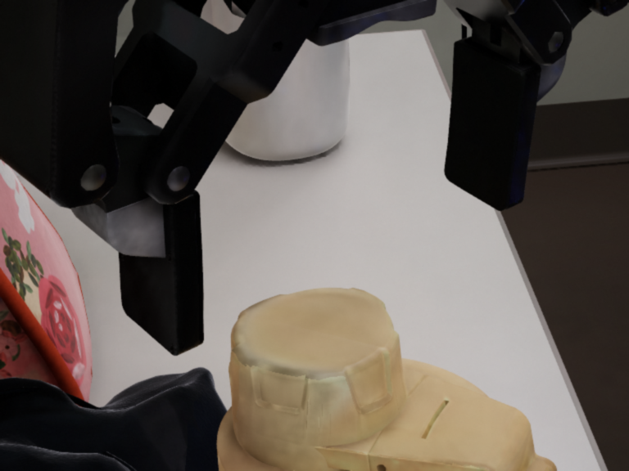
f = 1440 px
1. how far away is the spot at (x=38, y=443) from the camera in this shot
approximately 641 mm
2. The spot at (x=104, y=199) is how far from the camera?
approximately 265 mm
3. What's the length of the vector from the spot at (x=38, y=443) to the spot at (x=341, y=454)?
approximately 345 mm
